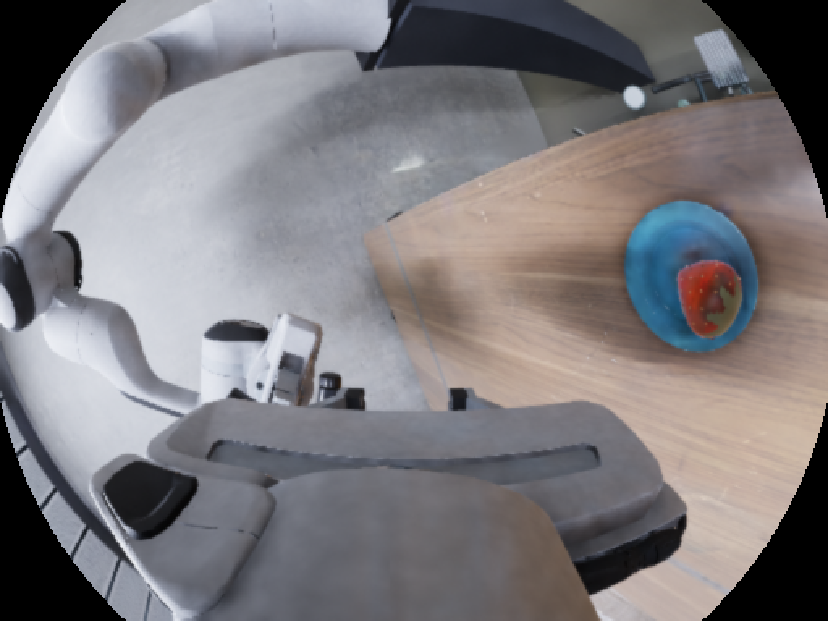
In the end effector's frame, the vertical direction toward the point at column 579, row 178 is up.
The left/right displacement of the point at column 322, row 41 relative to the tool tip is 10.7 cm to the left.
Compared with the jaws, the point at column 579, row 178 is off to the right.
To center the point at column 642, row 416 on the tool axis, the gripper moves 21.4 cm to the right and 4.4 cm down.
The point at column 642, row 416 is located 21.9 cm from the end effector's fingertips.
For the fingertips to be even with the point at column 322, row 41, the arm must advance 11.4 cm.
